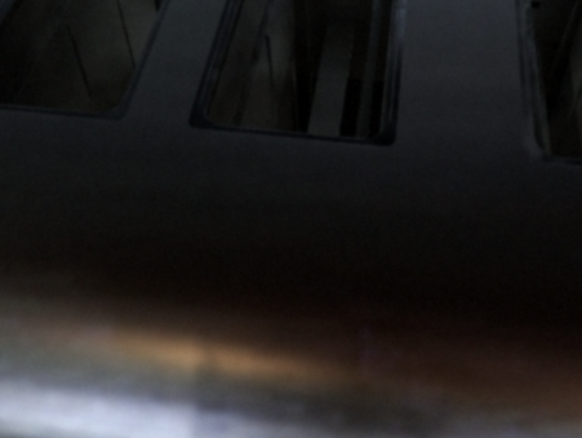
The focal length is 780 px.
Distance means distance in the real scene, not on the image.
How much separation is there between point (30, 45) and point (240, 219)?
89 millimetres

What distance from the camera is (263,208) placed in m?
0.142

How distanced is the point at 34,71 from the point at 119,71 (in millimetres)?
67

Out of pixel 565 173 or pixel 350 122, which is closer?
pixel 565 173

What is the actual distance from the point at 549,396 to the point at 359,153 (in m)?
0.054

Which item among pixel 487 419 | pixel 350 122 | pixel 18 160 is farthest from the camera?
pixel 350 122

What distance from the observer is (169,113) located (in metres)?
0.156

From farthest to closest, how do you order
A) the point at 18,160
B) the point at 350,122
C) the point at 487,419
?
the point at 350,122 > the point at 18,160 > the point at 487,419

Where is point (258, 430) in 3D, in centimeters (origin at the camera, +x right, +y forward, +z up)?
(-0.5, 12.9, -3.4)

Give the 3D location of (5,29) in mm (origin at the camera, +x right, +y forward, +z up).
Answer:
(-68, 180, 45)

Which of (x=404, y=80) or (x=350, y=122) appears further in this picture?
(x=350, y=122)

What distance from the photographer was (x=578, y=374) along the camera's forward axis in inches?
4.97

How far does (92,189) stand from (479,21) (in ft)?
0.302

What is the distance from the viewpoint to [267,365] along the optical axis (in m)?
0.130

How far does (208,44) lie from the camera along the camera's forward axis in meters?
0.168

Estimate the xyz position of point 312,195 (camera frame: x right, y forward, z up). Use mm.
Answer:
(4, 144, 4)

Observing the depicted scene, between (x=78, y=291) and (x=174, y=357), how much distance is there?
0.021m

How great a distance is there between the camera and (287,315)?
132 millimetres

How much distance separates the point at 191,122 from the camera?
0.154 m

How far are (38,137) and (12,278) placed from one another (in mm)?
31

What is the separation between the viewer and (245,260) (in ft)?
0.448

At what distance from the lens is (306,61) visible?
305 millimetres

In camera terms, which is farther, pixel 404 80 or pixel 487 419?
pixel 404 80
